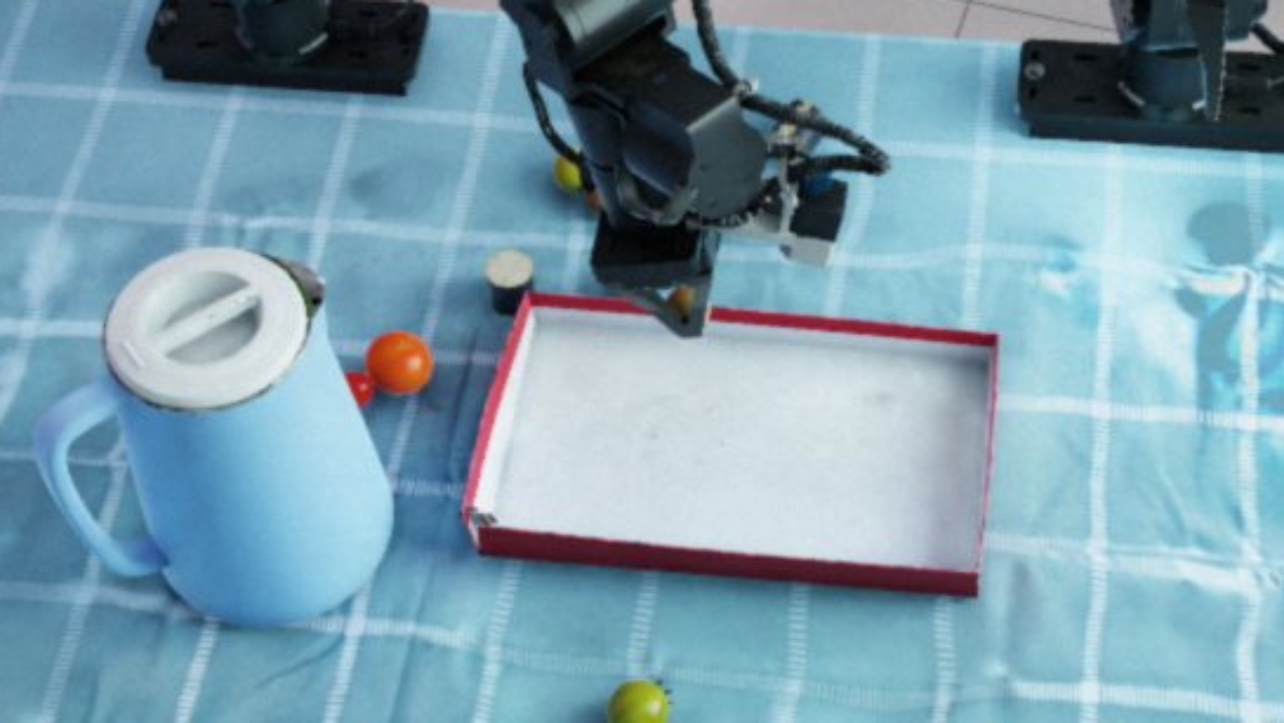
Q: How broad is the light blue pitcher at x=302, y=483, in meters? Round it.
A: around 0.2 m
